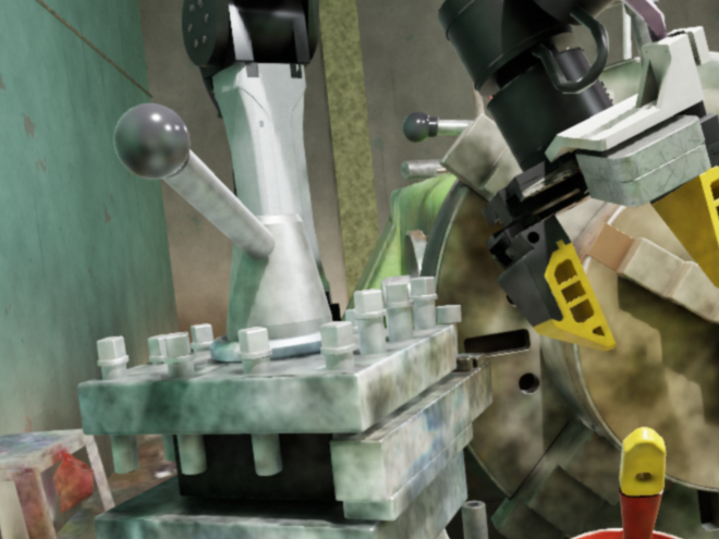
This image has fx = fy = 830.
**Which object lies further away from the lens, the stool at (31, 458) or the tool post lever at (272, 250)?**
The stool

**closer to camera: point (584, 472) or point (317, 318)?**
Point (317, 318)

**From point (584, 472), how far is the tool post lever at (272, 250) in inches? A rough figure will do.**
13 inches

**Depth-wise, which is further back, point (572, 517) or point (468, 23)?**
Point (572, 517)

**Which is the more faraway one, point (440, 408) or point (579, 500)?**
Point (579, 500)

**If I'm looking through this camera, how far away is point (343, 451) in inches? A rough figure will do.**
13 inches

